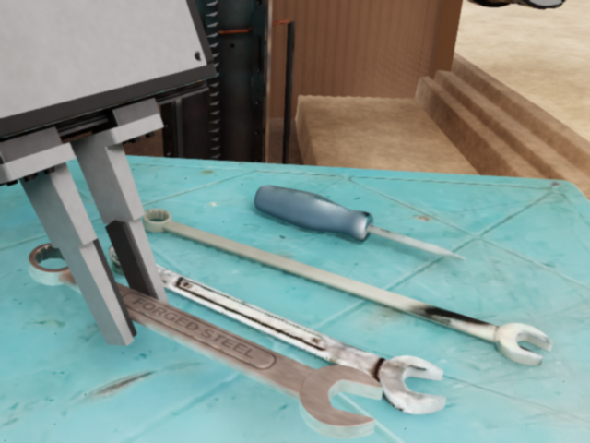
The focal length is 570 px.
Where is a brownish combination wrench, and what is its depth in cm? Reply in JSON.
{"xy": [322, 417], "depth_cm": 18.6}
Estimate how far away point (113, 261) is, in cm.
33.5
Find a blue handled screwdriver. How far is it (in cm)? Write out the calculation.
Pixel: (325, 213)
Opposite edges: (356, 240), (363, 211)
Size in the image = √((363 - 356)² + (240 - 211)²) = 30 px
Real size ≈ 2.0 cm
Depth = focal length · real size / size in the image = 570 · 2.0 / 30 = 38.0 cm
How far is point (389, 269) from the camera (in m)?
0.362
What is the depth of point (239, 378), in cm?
27.1
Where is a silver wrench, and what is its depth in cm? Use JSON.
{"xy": [509, 335], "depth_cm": 29.9}
